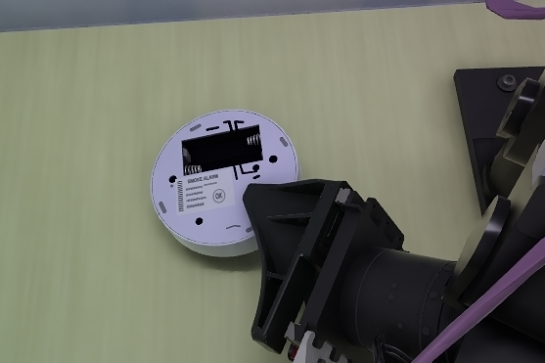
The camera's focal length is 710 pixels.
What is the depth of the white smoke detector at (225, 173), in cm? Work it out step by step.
Real size ≈ 10.5 cm
Edge pixels: (181, 243), (263, 115)
Apparent size = √((263 − 181)² + (243 − 115)²) = 152 px
Distance = focal length × real size / apparent size = 710 × 10.5 / 152 = 49.0 cm
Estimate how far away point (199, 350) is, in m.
0.475
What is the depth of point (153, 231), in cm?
51.5
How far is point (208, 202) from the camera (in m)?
0.468
